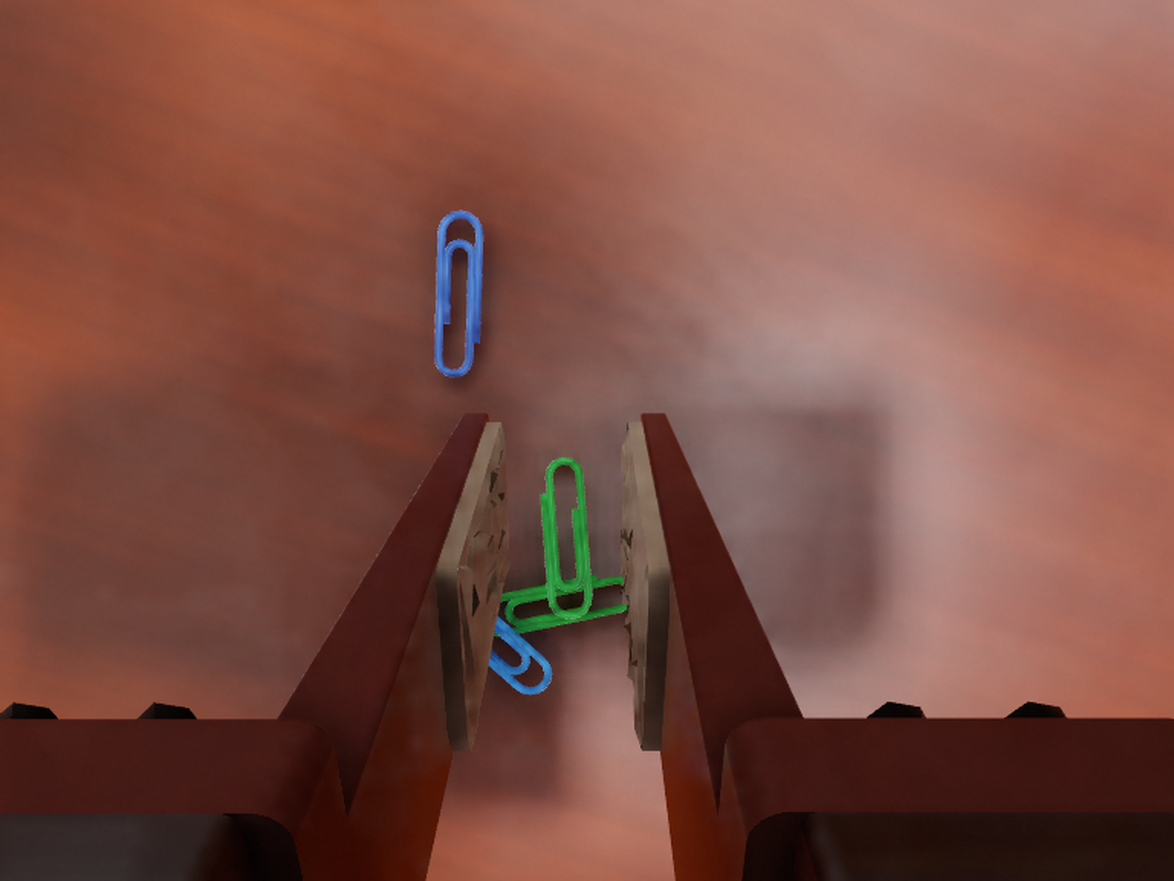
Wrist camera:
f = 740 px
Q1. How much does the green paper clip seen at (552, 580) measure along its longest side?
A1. I make the green paper clip seen at (552, 580) about 28 mm.

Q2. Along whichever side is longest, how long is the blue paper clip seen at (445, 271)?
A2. 28 mm, roughly.

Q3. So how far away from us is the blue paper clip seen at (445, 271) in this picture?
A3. About 125 mm.

